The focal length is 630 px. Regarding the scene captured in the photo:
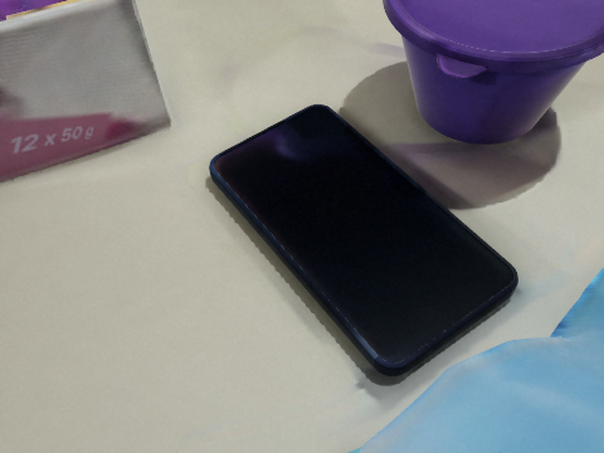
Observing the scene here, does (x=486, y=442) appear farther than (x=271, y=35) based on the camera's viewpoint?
No

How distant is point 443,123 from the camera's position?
0.35 meters

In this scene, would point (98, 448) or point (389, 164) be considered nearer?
point (98, 448)

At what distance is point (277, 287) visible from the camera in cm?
30.8

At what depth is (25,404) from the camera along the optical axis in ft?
0.90

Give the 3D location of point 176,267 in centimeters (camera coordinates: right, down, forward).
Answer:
(-6.4, 2.1, 31.7)

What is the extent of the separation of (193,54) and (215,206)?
0.449 feet

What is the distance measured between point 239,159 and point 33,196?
0.394ft

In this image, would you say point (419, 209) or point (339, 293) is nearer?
point (339, 293)

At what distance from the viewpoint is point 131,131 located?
369 millimetres

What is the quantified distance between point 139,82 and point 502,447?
0.27 m

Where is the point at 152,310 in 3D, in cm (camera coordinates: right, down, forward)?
(-7.3, 4.1, 30.2)

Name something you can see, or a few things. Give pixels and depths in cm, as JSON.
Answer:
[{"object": "black phone", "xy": [308, 161], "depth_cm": 34.4}]

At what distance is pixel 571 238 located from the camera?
31.9 cm

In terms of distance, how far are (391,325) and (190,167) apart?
0.496ft

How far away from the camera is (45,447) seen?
0.863ft

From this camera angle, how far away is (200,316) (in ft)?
0.98

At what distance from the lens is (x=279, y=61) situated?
0.41m
